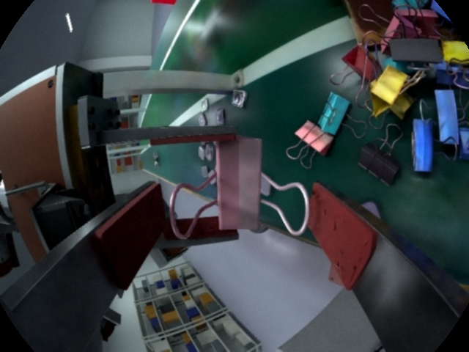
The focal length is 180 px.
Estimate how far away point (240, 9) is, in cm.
32.8
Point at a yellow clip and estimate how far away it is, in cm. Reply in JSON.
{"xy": [385, 88], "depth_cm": 11.0}
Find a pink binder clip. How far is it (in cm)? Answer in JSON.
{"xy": [242, 174], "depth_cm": 9.6}
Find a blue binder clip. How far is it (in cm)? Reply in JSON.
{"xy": [424, 142], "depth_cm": 10.9}
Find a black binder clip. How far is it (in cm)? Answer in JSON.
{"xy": [379, 158], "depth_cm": 16.3}
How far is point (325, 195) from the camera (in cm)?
6.3
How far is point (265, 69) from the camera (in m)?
0.314
